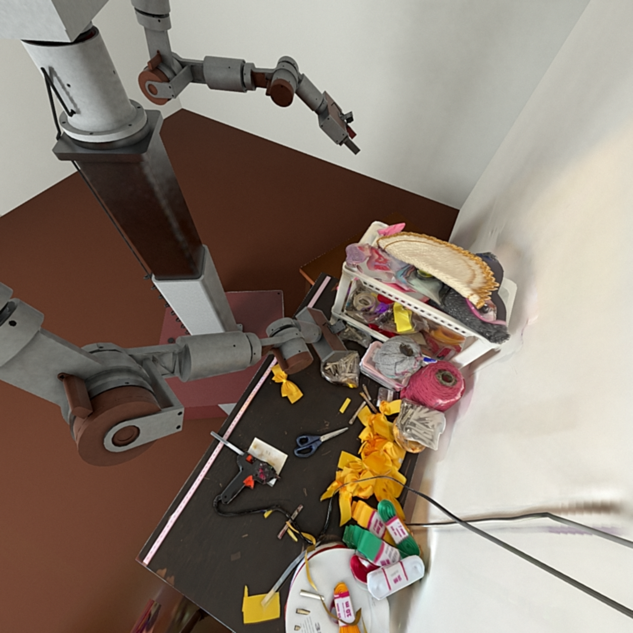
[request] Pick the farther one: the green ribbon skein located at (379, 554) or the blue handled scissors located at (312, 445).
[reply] The blue handled scissors.
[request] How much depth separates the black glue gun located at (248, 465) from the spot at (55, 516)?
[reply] 52.6 centimetres.
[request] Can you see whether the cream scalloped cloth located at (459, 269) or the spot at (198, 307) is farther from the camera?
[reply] The spot at (198, 307).
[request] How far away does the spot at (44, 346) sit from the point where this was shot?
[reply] 26.4 centimetres.
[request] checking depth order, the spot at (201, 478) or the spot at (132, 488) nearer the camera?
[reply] The spot at (201, 478).
